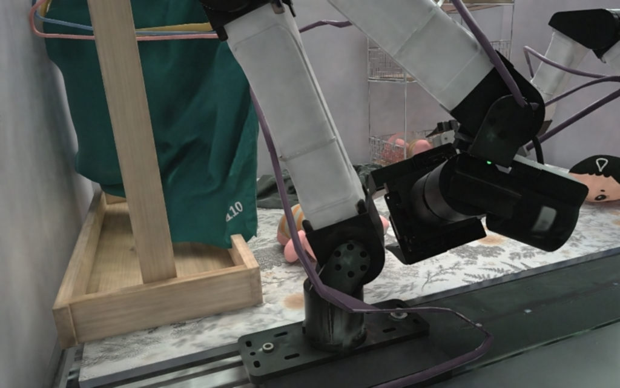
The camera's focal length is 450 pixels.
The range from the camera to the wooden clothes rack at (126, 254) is 74cm.
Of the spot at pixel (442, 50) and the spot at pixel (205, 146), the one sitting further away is the spot at pixel (205, 146).
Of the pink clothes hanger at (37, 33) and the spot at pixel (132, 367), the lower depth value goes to the spot at pixel (132, 367).
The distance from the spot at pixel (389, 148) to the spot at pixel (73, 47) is 76cm.
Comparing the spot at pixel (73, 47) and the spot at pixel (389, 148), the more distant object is the spot at pixel (389, 148).
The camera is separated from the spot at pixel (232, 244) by 67cm.
